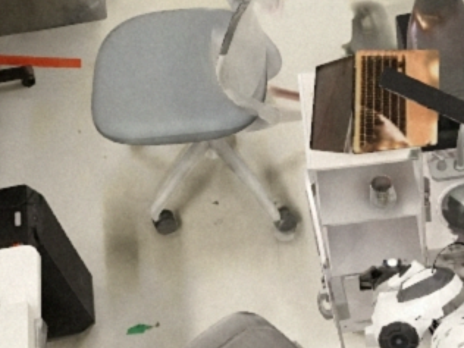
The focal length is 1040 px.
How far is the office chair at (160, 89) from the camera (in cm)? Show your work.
Physical span ≈ 49.7 cm
Opposite edges: (91, 93), (267, 83)
Apparent span = √((267 − 91)² + (93 − 83)²) = 176 px
Distance from the camera = focal length × physical span / apparent span = 1040 × 49.7 / 176 = 293.7 cm
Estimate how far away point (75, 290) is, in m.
2.90
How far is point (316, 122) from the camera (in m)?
2.10
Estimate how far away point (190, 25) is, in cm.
302.6
